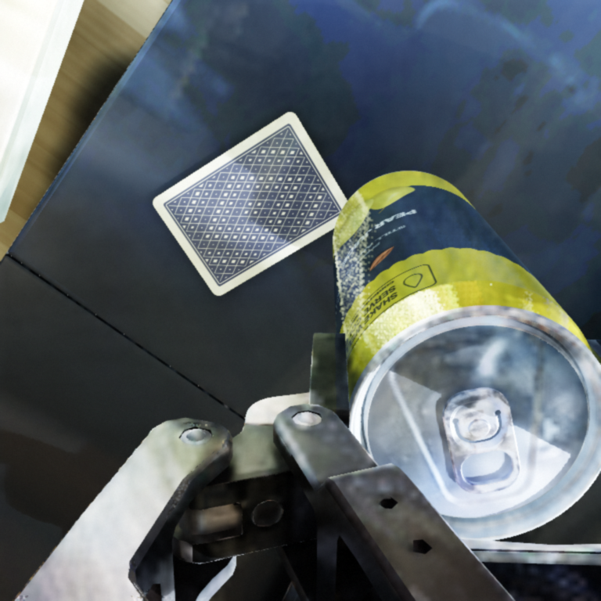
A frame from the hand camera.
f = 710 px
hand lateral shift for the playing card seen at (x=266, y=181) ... 0.061 m left
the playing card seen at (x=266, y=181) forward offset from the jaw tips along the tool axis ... 0.210 m
